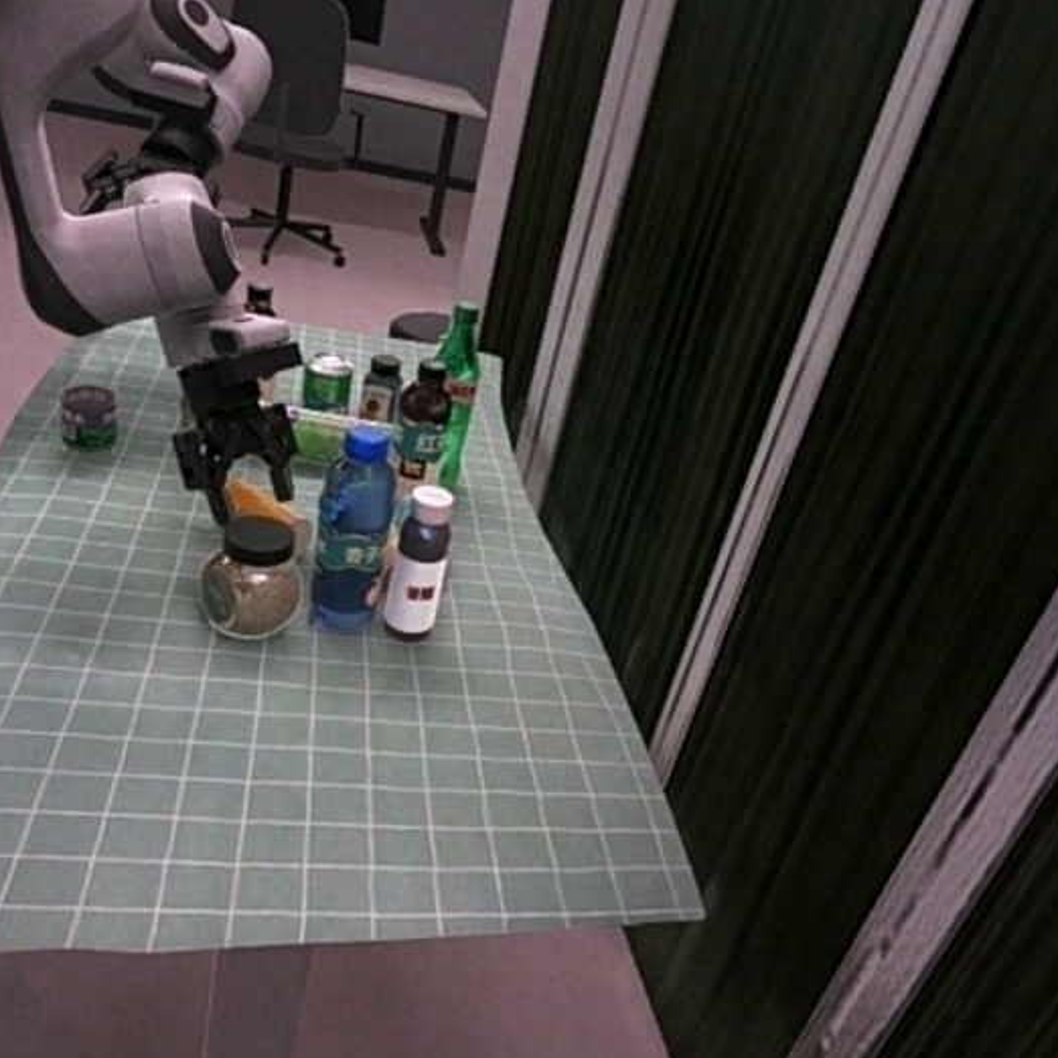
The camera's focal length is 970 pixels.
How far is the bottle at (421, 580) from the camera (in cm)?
91.3
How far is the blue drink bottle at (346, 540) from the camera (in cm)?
90.1
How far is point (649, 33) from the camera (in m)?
1.462
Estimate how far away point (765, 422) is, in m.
1.289
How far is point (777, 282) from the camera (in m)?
1.265
